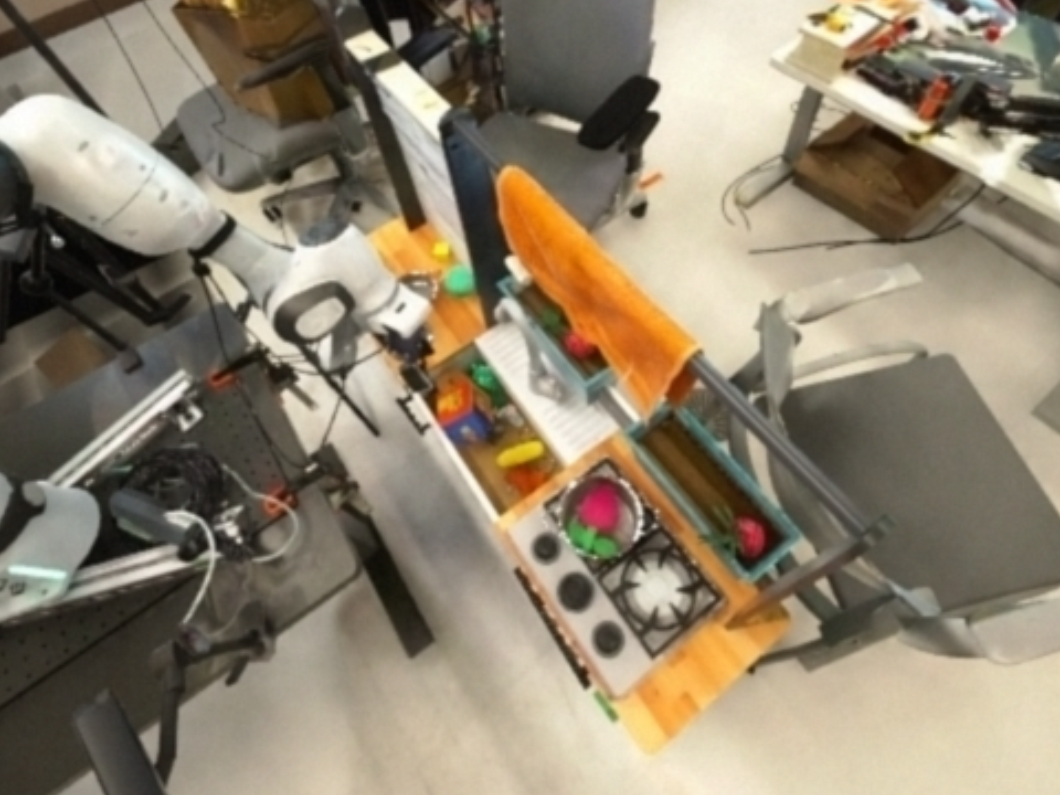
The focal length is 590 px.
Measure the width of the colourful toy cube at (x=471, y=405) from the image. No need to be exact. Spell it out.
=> four inches
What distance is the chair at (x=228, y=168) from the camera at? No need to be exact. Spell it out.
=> sixty-four inches
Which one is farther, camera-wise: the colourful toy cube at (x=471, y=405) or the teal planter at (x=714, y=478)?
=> the colourful toy cube
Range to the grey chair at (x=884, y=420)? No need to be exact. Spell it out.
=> forty-six inches
